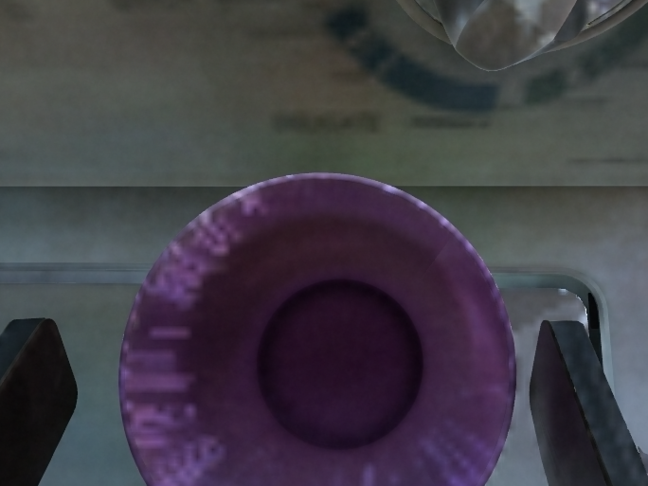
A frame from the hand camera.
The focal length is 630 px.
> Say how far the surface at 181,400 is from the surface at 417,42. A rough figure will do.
Roughly 10 cm.
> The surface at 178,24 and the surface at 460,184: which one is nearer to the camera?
The surface at 178,24.
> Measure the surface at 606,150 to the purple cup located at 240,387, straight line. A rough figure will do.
Roughly 13 cm.
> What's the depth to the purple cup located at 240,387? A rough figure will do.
Roughly 19 cm.
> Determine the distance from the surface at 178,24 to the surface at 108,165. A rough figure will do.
Roughly 7 cm.
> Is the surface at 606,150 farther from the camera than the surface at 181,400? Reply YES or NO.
YES.
